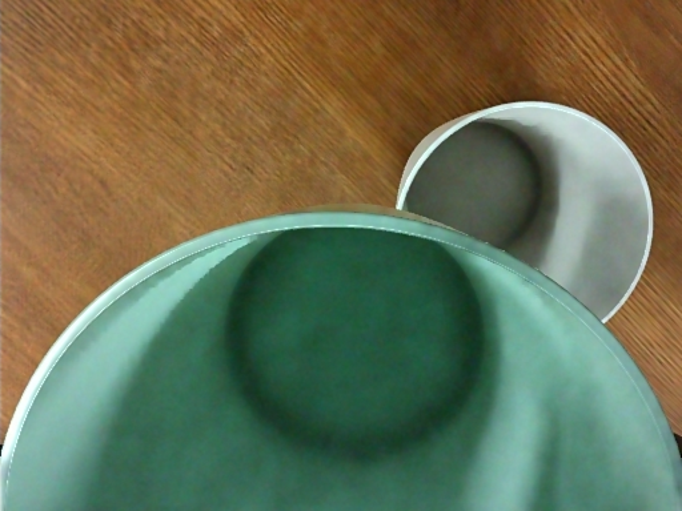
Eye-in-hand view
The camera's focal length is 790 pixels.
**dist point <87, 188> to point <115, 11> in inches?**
The distance separating point <87, 188> and point <115, 11> is roughly 2.7 inches.

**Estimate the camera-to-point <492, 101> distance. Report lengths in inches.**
Seen from the camera, point <492, 101> lies at a depth of 12.0 inches.

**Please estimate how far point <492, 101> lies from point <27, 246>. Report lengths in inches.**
The segment joining point <492, 101> and point <27, 246> has a length of 7.6 inches.

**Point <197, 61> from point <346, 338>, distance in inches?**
Going straight from point <197, 61> to point <346, 338> covers 6.7 inches.

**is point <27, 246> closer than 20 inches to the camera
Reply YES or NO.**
YES

